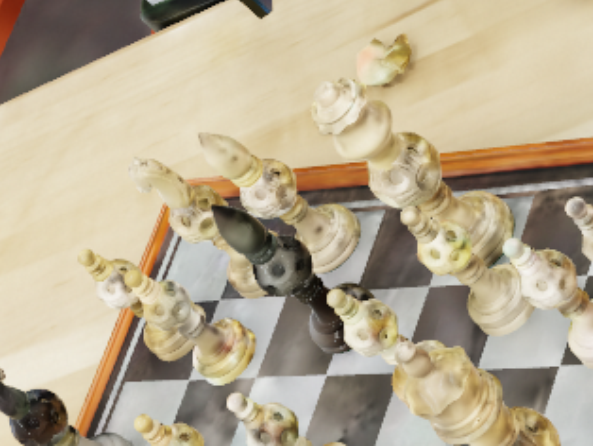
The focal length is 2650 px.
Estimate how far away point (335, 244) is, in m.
1.112
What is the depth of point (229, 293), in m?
1.154
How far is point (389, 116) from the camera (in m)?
1.019
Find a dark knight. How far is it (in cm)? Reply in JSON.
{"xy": [34, 407], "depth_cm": 110.0}
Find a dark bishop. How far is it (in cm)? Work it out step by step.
Position in the image: (293, 259)
Edges: (269, 294), (305, 245)
Size in pixels = √((305 - 269)² + (294 - 245)²) = 61 px
Actual size ≈ 2.5 cm
Depth = focal length × actual size / size in pixels = 2650 × 2.5 / 61 = 108.6 cm
